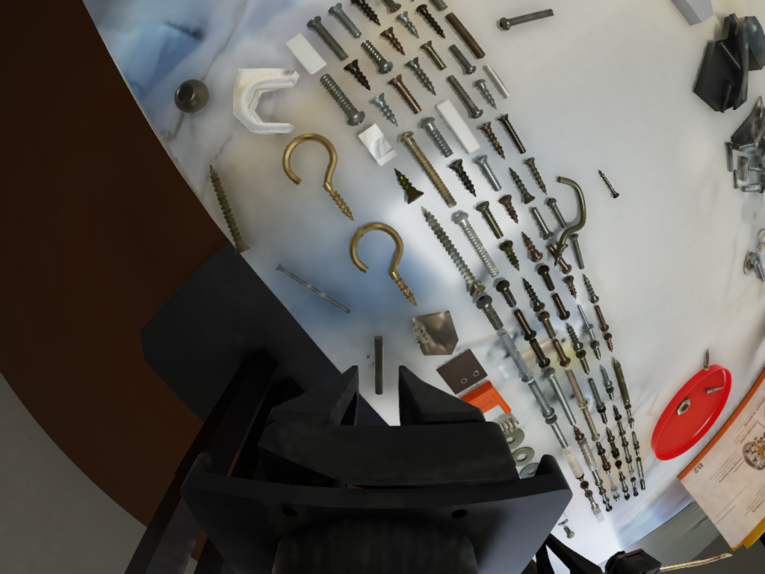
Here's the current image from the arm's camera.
The left/right gap between the gripper fingers and the surface at (474, 391) measures 55 mm to the right.
Depth aside, aligning with the red lid at pixel (680, 428) needs a move of 284 mm to the right and 97 mm down.
The left/right gap between the gripper fingers and the brass hook at pixel (346, 210) measures 14 mm to the left.
